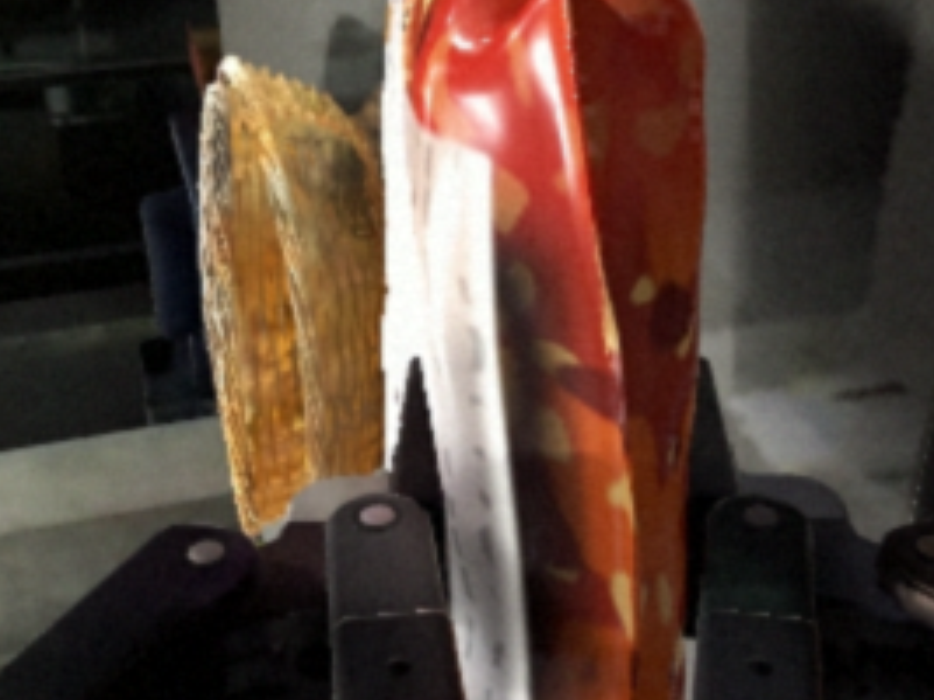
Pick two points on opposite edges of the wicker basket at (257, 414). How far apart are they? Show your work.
Real size: about 3.3 cm
Edges: (206, 312), (289, 300)
Apparent size = sqrt((289 - 206)^2 + (312 - 300)^2) = 84 px
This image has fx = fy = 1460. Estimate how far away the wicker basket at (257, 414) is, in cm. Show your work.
Depth = focal length * real size / apparent size = 1460 * 3.3 / 84 = 57.4 cm
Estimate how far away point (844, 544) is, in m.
0.168
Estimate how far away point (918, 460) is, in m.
0.261
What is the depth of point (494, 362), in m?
0.161
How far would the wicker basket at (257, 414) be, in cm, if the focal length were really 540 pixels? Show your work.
Depth = focal length * real size / apparent size = 540 * 3.3 / 84 = 21.2 cm
